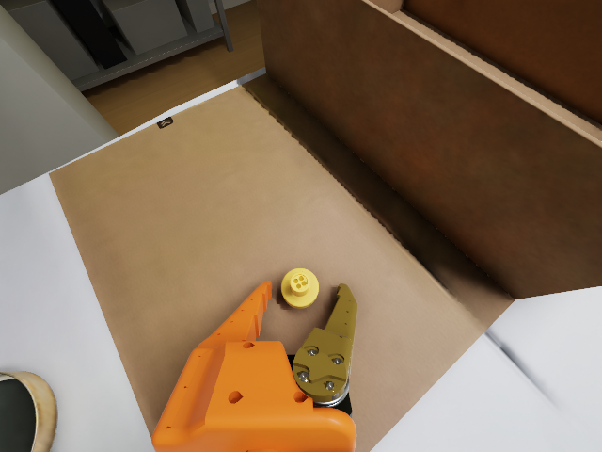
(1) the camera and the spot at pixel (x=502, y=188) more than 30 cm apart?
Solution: No
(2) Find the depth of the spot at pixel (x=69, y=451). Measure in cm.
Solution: Its depth is about 13.8 cm.
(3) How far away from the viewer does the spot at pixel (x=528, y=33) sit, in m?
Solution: 0.240 m or so.
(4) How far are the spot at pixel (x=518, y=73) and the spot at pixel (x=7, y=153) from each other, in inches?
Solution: Estimated: 36.2 in.
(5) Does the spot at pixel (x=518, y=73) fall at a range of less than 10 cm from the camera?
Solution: No
